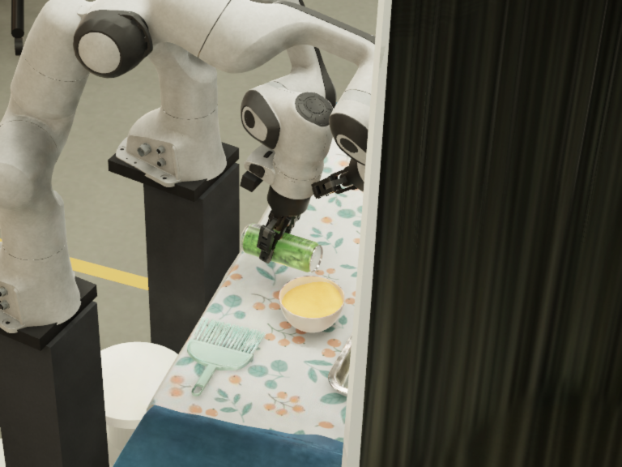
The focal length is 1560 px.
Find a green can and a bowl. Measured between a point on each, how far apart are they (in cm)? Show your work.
Green can: pixel (292, 254), depth ≈ 279.4 cm
Bowl: pixel (325, 306), depth ≈ 275.9 cm
Offset in the image plane ≈ 10.7 cm
Depth offset = 279.4 - 275.9 = 3.5 cm
Total distance = √(offset in the image plane² + depth offset²) = √(10.7² + 3.5²) = 11.3 cm
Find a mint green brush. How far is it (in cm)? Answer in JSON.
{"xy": [222, 353], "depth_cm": 270.2}
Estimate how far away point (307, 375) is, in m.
2.68
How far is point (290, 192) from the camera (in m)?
2.69
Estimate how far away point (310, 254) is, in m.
2.79
